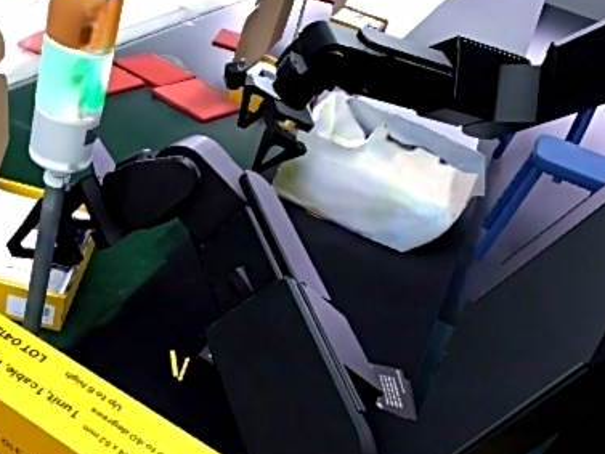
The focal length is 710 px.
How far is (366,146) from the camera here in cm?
112.5

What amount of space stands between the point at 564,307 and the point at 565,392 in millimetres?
48

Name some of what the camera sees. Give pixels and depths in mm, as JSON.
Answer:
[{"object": "white container", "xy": [395, 199], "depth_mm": 1120}]

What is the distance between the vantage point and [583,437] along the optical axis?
0.856 m

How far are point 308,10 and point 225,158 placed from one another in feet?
5.711

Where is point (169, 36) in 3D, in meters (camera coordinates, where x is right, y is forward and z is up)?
(-0.326, 1.685, 0.456)

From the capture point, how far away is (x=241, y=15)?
6.615 feet

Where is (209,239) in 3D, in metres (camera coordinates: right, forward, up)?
(-0.086, 0.628, -0.011)

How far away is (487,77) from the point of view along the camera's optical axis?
3.517ft

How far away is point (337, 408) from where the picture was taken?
447 mm

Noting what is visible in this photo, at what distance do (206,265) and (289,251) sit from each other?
0.256 feet

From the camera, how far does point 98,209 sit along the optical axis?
62.5 centimetres

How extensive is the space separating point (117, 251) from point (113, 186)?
0.980ft

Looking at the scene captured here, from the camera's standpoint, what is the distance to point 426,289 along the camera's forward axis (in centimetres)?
107.2

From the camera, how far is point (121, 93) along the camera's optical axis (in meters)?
1.322
